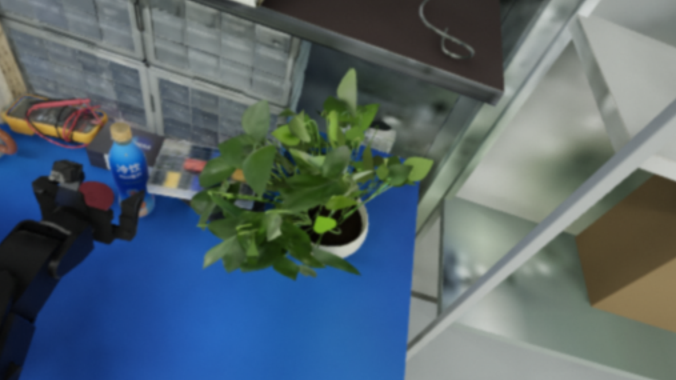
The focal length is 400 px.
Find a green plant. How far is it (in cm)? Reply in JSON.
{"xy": [323, 230], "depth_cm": 63.4}
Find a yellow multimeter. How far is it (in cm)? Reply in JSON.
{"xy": [83, 127], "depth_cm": 84.1}
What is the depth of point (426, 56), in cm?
56.1
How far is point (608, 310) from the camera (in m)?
1.03
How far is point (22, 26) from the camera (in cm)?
75.9
